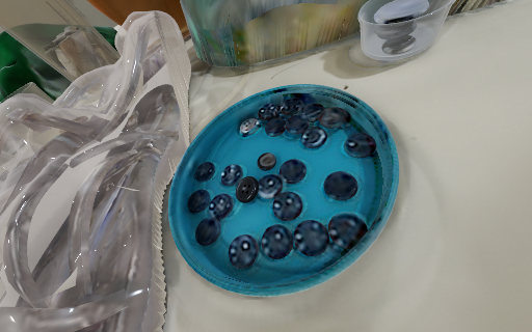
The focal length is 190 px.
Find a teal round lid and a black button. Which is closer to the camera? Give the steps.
Teal round lid: pixel (232, 145), depth ≈ 11.6 cm
Black button: pixel (314, 236), depth ≈ 6.9 cm
Comparison: 6.9 < 11.6
Answer: black button
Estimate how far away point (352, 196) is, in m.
0.07
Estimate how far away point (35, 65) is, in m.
0.33
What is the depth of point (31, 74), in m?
0.32
